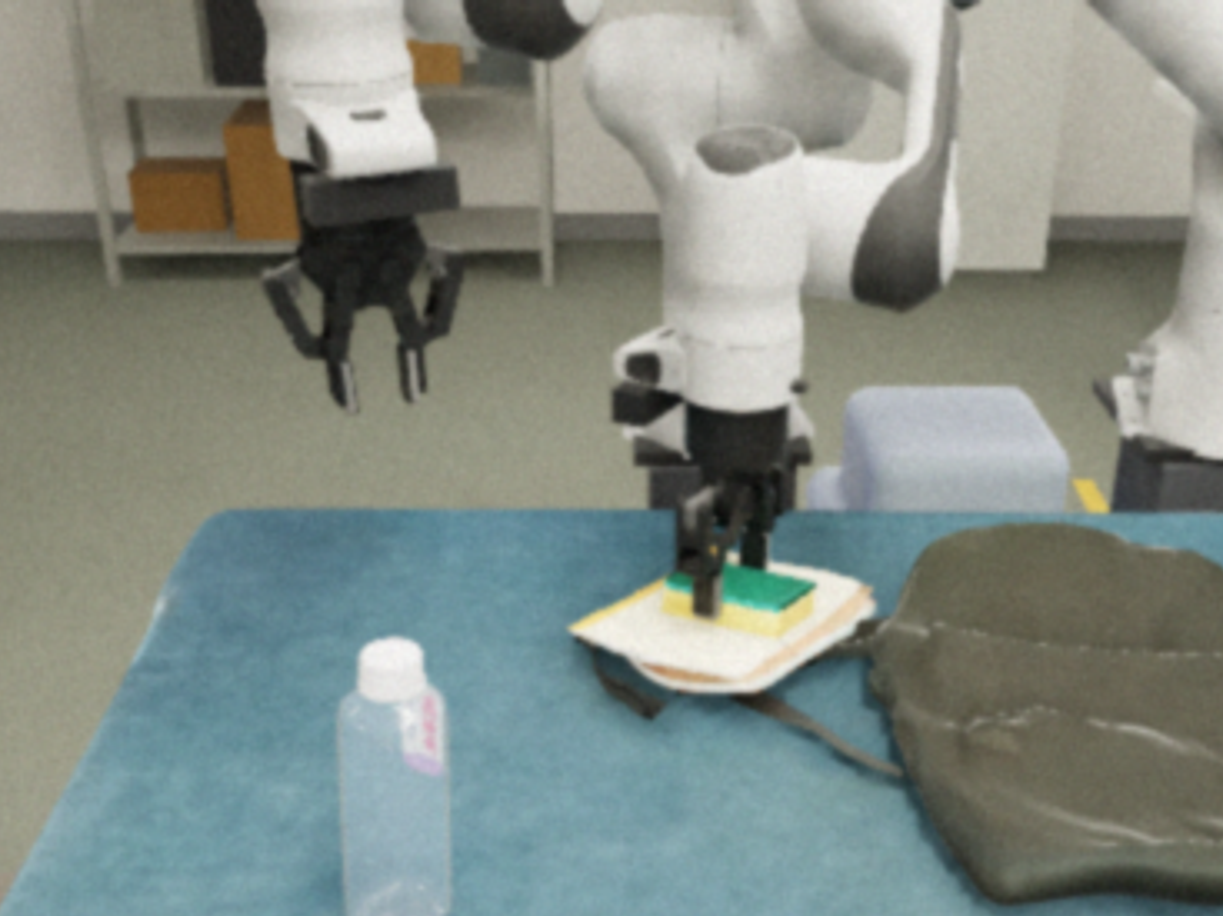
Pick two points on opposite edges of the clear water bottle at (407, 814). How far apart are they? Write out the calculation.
Actual span ≈ 6.0 cm
Endpoints: (339, 814), (449, 814)
Span in pixels = 449 - 339 = 110 px
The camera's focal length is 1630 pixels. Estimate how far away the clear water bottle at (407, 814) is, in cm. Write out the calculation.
Distance = focal length * actual span / span in pixels = 1630 * 6.0 / 110 = 88.9 cm
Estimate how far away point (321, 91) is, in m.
0.970
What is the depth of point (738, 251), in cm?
107.3
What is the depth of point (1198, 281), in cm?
155.3
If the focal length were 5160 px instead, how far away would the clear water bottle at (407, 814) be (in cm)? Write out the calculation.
Distance = focal length * actual span / span in pixels = 5160 * 6.0 / 110 = 281.5 cm
